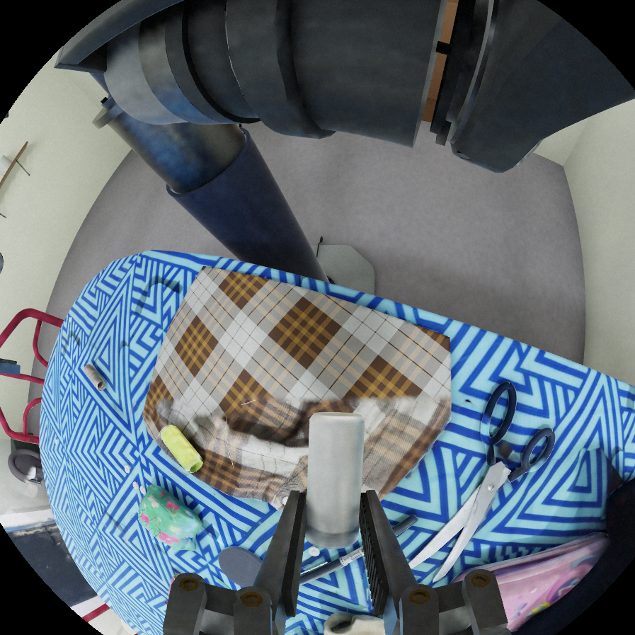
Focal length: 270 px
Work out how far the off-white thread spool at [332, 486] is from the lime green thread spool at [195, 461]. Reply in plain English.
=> About 19.3 centimeters.
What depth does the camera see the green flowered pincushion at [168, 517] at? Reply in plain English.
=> About 20.3 centimeters.
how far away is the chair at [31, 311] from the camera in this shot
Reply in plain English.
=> I'd say 40.6 centimeters.
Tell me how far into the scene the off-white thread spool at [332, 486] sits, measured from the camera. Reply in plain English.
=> Close to 9.8 centimeters.
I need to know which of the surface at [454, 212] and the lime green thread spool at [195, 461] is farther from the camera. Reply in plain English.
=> Farther: the surface at [454, 212]
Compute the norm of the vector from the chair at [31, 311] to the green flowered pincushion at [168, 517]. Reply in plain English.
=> About 66.6 centimeters apart.
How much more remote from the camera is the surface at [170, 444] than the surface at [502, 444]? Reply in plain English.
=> Just about 4.5 centimeters.
